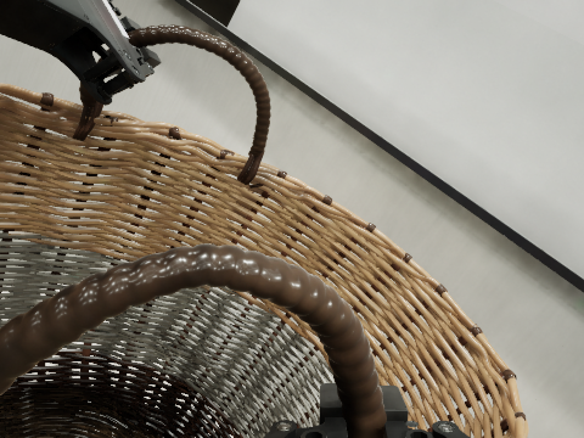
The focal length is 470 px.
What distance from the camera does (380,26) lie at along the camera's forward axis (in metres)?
0.600

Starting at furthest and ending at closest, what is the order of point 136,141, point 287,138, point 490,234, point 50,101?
point 287,138
point 490,234
point 136,141
point 50,101

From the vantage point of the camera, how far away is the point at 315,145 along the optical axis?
66.5cm

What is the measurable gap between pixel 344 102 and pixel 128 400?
439mm

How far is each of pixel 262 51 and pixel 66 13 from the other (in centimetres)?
51.8

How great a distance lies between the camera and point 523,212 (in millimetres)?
510

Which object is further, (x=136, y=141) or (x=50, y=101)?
(x=136, y=141)

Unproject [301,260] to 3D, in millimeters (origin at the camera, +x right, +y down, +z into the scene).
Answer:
(8, 36, 405)

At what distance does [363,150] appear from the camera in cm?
62.6

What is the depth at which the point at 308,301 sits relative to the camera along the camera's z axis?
0.126 metres

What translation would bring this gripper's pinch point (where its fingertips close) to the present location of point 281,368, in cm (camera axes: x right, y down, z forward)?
(-3.3, 6.9, 26.5)

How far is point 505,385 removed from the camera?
309mm

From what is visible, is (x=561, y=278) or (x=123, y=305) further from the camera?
(x=561, y=278)

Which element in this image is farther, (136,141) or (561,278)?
(561,278)

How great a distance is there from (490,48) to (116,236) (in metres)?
0.450

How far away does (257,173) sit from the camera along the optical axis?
1.231 ft

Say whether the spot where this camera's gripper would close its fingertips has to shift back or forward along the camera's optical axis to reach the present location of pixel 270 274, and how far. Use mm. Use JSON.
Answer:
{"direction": "back", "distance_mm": 47}

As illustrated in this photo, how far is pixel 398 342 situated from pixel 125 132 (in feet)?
0.867

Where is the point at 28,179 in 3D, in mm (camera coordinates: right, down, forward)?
(-190, -29, 355)

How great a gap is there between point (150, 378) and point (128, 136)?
10.13 inches

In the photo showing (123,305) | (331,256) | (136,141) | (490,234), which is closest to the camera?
(123,305)

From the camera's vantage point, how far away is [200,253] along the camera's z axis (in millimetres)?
115

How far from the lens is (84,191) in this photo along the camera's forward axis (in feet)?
1.207

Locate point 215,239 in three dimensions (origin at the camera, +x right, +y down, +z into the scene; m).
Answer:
(-0.064, 0.017, 0.406)

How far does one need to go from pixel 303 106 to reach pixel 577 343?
0.458 m

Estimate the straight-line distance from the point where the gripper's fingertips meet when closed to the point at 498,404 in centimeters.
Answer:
18.6

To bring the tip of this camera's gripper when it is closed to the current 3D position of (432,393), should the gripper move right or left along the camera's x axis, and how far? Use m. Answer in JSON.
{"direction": "right", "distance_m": 0.082}
